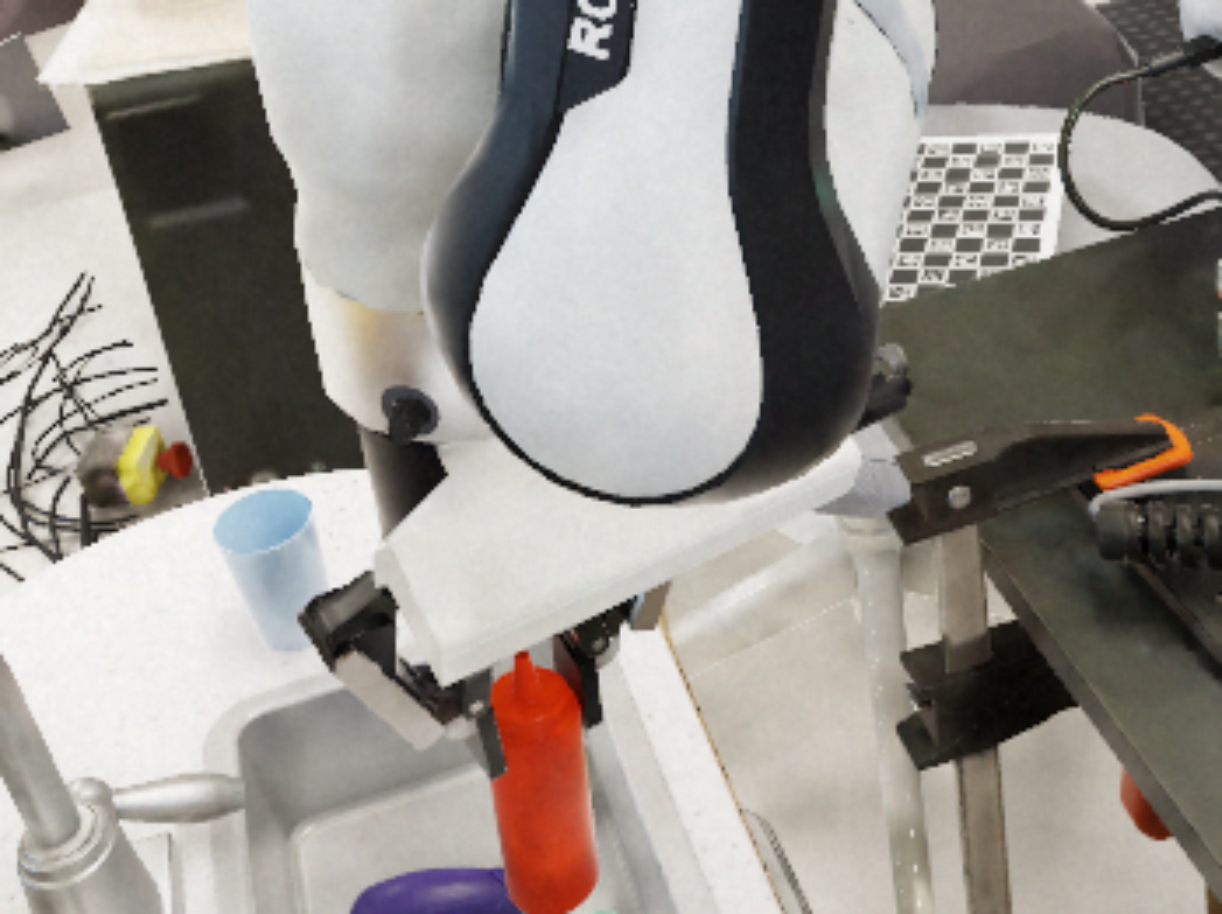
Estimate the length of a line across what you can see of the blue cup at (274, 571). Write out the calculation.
Physical size ≈ 4.1 cm
Edges: (238, 589), (321, 550)
Size in pixels = √((321 - 238)² + (589 - 550)²) = 92 px
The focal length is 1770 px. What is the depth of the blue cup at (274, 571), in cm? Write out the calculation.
Depth = focal length · physical size / size in pixels = 1770 · 4.1 / 92 = 78.9 cm
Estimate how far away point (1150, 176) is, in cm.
130.9
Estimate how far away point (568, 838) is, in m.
0.642
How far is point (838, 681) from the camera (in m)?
1.535
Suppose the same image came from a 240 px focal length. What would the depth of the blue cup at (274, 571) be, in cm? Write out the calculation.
Depth = focal length · physical size / size in pixels = 240 · 4.1 / 92 = 10.7 cm
